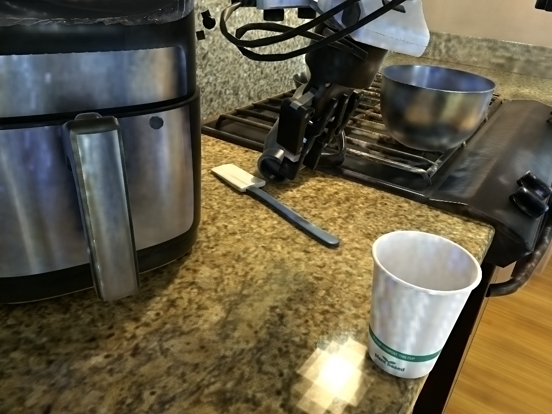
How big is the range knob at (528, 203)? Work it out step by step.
True size ≈ 5.2 cm
Opposite edges: (514, 192), (541, 215)
Size in the image = sqrt((541 - 514)^2 + (215 - 192)^2) = 35 px
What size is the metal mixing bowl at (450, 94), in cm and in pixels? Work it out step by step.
True size ≈ 17.2 cm
Opposite edges: (380, 102), (485, 114)
Size in the image = sqrt((485 - 380)^2 + (114 - 102)^2) = 106 px
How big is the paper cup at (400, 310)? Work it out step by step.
True size ≈ 12.8 cm
Opposite edges: (373, 360), (440, 237)
Size in the image = sqrt((440 - 373)^2 + (360 - 237)^2) = 140 px
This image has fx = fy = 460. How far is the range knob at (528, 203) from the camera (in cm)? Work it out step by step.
Distance from the camera = focal length * true size / size in the image = 460 * 5.2 / 35 = 68.3 cm
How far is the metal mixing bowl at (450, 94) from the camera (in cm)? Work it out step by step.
Distance from the camera = focal length * true size / size in the image = 460 * 17.2 / 106 = 74.6 cm
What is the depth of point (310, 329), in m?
0.458
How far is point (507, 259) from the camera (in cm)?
67.4
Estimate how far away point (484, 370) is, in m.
1.565
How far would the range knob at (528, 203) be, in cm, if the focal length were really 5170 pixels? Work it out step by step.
Distance from the camera = focal length * true size / size in the image = 5170 * 5.2 / 35 = 768.1 cm
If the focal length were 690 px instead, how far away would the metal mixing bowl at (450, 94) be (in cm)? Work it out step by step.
Distance from the camera = focal length * true size / size in the image = 690 * 17.2 / 106 = 112.0 cm
